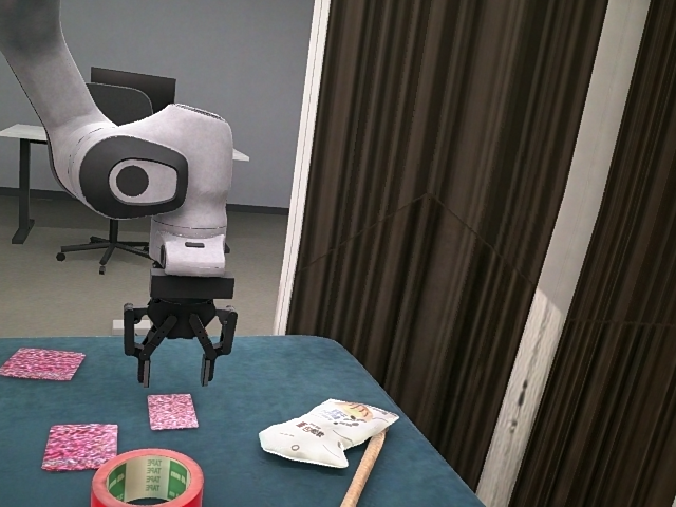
the depth at the pink cards at (49,361) (cm)? 84.0
Please compute the straight-line distance between the spot at (412,69) and the white crumpled snack bag at (354,426). [cm] 61.3
For the wooden drumstick at (346,502) and the white crumpled snack bag at (354,426), whose distance to the camera is larger? white crumpled snack bag
distance from camera to the pink card at (181,413) (cm)? 75.6
Give me the range from the camera to the spot at (413,354). [cm] 111.6
Going by depth from the camera, is the spot at (133,160) the nearer one relative to the spot at (342,336)? yes
depth check: the spot at (547,214) vs the spot at (26,486), which is farther spot at (547,214)
